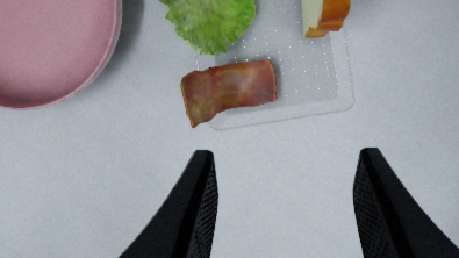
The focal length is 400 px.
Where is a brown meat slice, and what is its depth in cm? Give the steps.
Pixel: (226, 81)
Opposite edges: (221, 65), (235, 107)
Size in the image = sqrt((235 - 221)^2 + (107 - 65)^2) = 44 px
Physical size: about 4.4 cm
Distance from the camera = focal length * physical size / size in the image = 400 * 4.4 / 44 = 40.0 cm
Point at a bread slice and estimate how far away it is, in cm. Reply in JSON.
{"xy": [330, 1], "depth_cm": 26.0}
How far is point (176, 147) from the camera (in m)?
0.415
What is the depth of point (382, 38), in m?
0.389
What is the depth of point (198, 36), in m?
0.341
